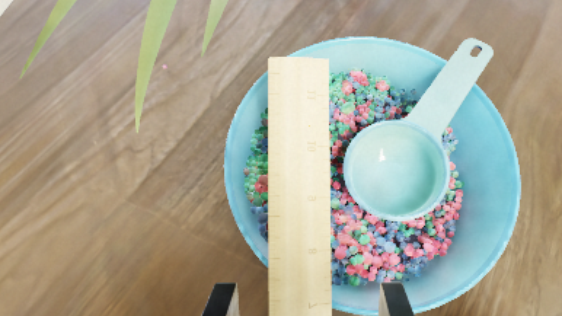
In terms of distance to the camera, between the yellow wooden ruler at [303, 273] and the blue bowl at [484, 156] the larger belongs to the blue bowl.
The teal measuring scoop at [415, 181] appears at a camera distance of 8.9 inches.
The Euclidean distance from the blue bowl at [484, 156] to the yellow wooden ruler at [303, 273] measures 5.5 inches.
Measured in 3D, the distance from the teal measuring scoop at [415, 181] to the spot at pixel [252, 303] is 5.3 inches.
